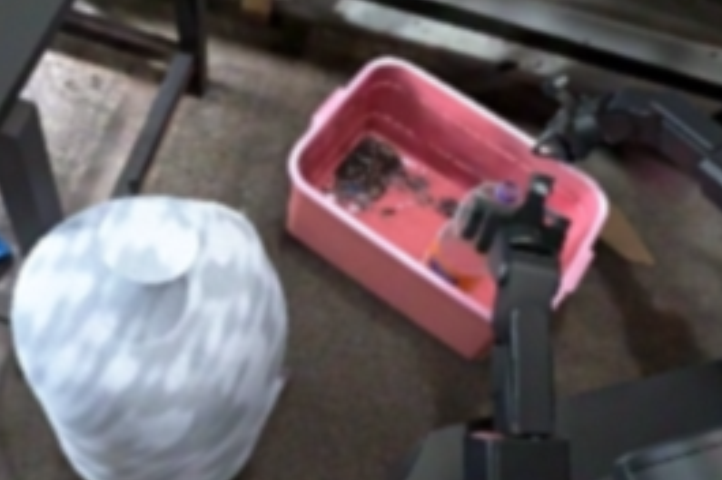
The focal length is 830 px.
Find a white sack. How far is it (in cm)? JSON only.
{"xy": [99, 347], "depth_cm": 82.3}
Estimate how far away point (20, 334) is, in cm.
87.6
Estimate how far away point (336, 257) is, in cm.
149.1
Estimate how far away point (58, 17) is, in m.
0.808
